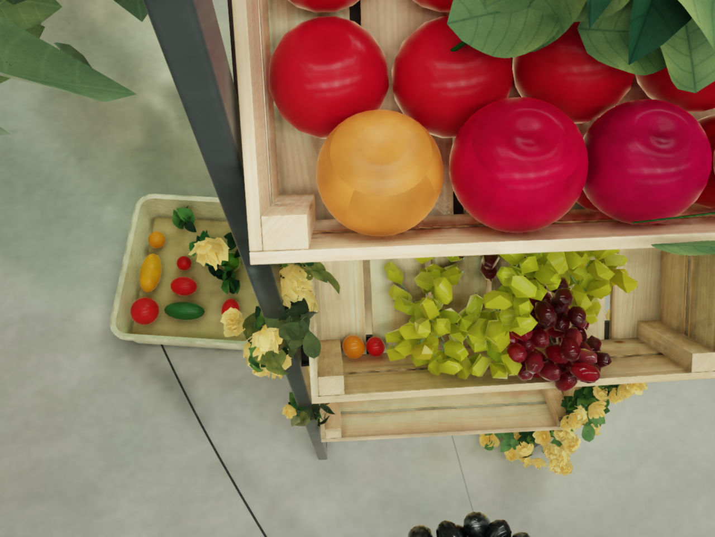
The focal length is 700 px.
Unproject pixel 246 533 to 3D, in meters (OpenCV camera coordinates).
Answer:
(-0.239, 0.566, 1.501)

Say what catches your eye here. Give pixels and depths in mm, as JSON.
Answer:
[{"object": "fruit", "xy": [384, 160], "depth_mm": 406}]

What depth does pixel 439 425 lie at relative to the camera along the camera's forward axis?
1211 mm

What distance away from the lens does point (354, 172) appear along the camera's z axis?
406mm

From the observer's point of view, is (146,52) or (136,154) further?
(146,52)

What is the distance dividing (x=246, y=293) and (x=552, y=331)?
104.4 centimetres

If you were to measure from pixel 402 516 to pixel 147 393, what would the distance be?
0.64 meters

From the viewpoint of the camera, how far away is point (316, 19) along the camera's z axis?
1.508ft

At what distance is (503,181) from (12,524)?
1.50 meters

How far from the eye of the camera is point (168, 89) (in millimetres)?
1958

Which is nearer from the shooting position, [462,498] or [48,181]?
[462,498]

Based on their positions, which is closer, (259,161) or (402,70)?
(259,161)

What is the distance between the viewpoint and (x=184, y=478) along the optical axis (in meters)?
1.54

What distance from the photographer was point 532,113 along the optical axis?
1.338 feet

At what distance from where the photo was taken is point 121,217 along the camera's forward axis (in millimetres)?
1799

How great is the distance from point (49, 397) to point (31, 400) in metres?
0.04

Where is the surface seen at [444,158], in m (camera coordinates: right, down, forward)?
(0.066, -0.083, 0.533)

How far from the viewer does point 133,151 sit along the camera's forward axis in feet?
6.16
